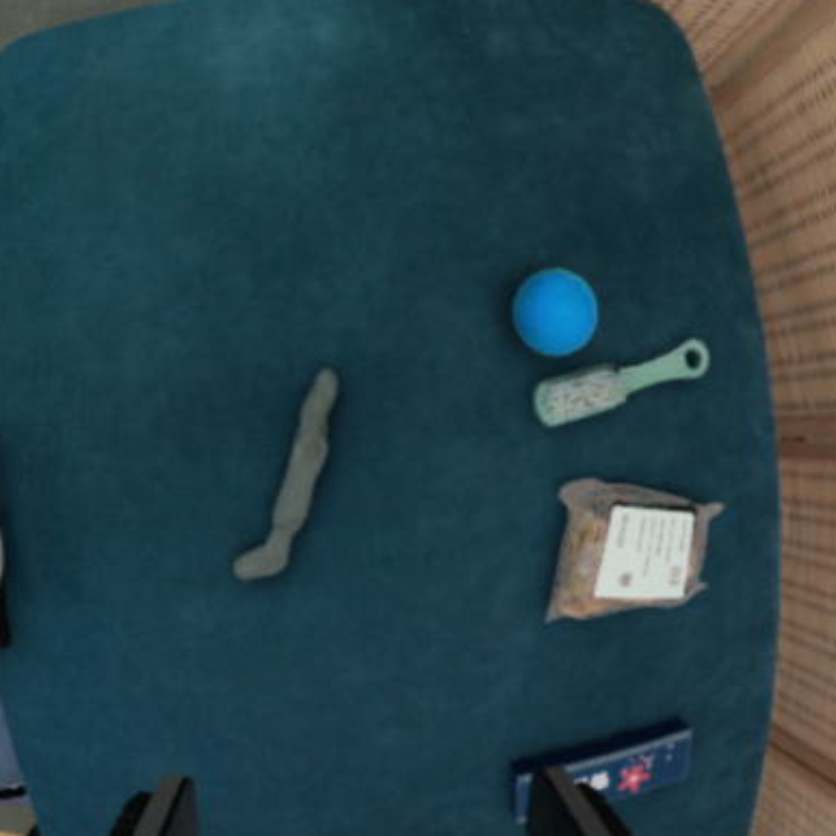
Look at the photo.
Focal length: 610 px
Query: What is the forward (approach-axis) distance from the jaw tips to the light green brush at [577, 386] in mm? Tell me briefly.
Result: 292 millimetres in the pointing direction.
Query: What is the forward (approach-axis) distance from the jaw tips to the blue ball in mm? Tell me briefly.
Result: 250 millimetres in the pointing direction.
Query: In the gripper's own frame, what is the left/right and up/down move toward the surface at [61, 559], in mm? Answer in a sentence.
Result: You'd move 219 millimetres left and 17 millimetres down.
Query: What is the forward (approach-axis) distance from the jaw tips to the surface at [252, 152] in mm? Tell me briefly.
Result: 310 millimetres in the pointing direction.
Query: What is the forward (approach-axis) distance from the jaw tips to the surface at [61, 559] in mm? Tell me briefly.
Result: 306 millimetres in the pointing direction.
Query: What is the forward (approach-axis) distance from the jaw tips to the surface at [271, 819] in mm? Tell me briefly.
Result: 304 millimetres in the pointing direction.
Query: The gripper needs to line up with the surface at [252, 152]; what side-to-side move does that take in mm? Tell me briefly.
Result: For the surface at [252, 152]: 70 millimetres left.
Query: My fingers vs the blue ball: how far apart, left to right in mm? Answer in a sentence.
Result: It comes to 142 millimetres right.
